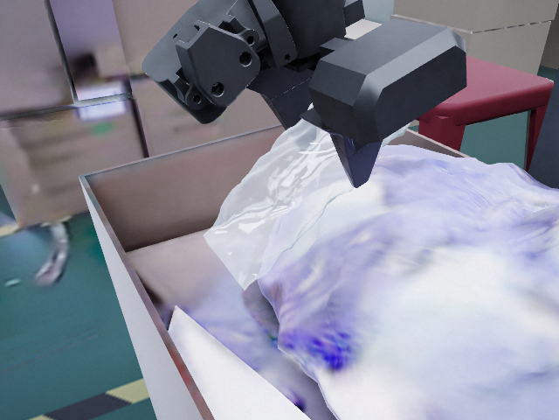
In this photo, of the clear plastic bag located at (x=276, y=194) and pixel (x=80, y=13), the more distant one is pixel (x=80, y=13).
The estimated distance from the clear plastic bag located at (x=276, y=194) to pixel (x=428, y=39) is 5 in.
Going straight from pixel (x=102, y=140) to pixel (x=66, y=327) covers 22 in.
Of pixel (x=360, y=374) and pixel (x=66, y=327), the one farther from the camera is pixel (x=66, y=327).
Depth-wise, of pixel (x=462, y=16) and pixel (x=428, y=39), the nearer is pixel (x=428, y=39).
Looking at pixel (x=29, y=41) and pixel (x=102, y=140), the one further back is pixel (x=102, y=140).
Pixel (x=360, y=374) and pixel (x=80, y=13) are 44 in apart.
